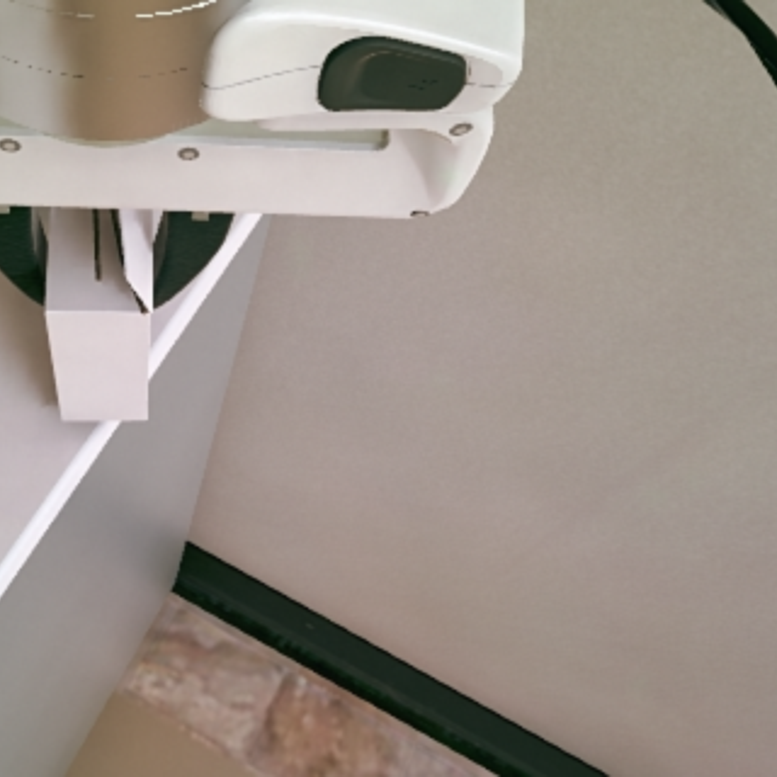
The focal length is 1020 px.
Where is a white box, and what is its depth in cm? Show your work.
Pixel: (83, 350)
Opposite edges: (44, 313), (152, 313)
Size in the image = 152 - 44 = 108 px
True size ≈ 3.5 cm
Depth = focal length * true size / size in the image = 1020 * 3.5 / 108 = 33.1 cm
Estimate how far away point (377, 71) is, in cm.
20.2
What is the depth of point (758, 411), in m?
0.511
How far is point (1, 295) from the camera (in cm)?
43.6
